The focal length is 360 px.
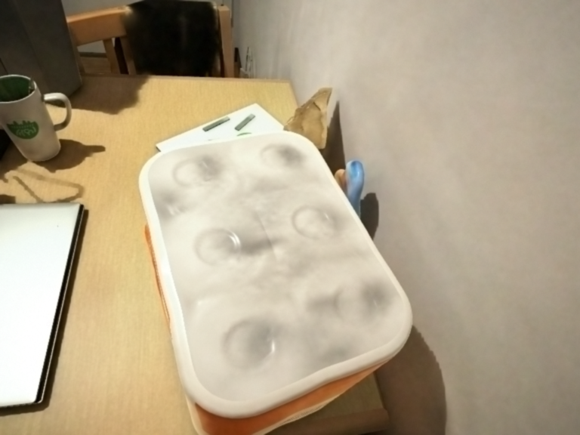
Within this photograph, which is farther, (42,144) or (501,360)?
(42,144)

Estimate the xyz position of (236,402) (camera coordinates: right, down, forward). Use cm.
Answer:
(-4.1, 14.4, 28.3)

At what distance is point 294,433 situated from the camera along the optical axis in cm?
53.2

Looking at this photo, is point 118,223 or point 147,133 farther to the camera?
point 147,133

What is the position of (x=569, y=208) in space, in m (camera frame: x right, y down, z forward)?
(0.205, -0.007, 0.267)

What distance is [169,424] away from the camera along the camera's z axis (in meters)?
0.516

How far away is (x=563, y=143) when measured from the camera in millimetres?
269

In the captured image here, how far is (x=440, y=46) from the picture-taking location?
399 millimetres

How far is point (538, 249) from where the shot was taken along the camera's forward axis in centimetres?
29.3

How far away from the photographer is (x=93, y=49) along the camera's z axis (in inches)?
87.71

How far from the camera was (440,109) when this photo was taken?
40.4cm

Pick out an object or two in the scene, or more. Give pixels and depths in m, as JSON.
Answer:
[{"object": "white mug", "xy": [20, 115], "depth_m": 0.659}]

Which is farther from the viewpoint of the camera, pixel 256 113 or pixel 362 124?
pixel 256 113

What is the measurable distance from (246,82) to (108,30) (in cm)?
38.5

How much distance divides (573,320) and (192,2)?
3.738ft

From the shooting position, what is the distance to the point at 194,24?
105.6 centimetres

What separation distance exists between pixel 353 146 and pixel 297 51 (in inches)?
18.45

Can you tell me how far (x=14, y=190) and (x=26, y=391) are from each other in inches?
15.62
